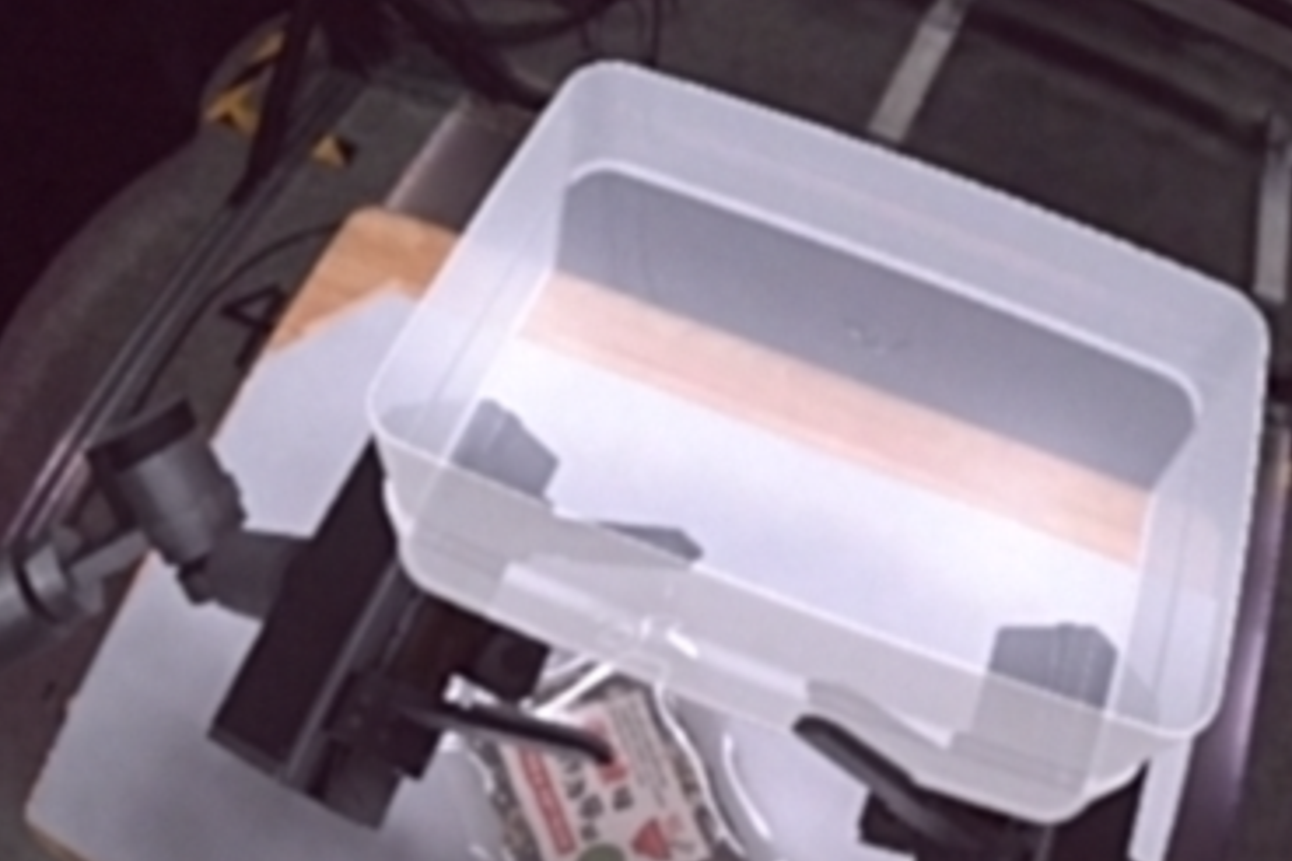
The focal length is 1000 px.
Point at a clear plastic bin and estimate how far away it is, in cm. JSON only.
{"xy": [957, 435], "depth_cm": 22.8}
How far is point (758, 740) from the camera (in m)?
0.65
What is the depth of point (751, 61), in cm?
180.4
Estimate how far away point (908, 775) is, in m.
0.28
